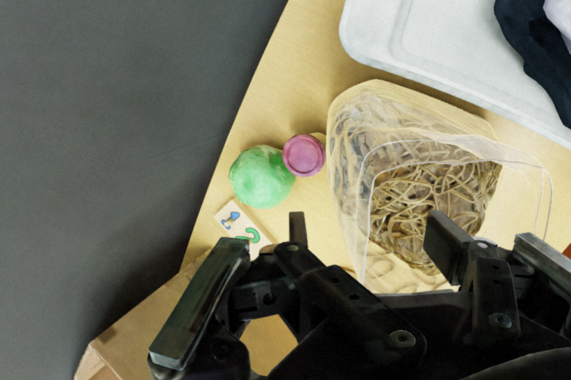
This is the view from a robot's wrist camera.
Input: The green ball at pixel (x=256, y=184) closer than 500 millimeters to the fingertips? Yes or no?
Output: yes
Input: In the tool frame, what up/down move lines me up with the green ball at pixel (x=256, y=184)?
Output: 4.7 centimeters down
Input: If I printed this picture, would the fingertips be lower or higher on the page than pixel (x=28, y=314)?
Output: higher
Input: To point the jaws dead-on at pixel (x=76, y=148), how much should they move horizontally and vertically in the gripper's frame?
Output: 23.9 centimeters left / 2.2 centimeters up
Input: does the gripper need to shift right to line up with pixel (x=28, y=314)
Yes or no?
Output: no
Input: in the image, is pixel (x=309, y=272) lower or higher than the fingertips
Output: lower
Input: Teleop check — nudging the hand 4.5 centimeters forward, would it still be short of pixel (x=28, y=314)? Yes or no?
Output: yes
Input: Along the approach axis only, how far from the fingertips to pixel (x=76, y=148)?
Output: about 12.0 centimeters
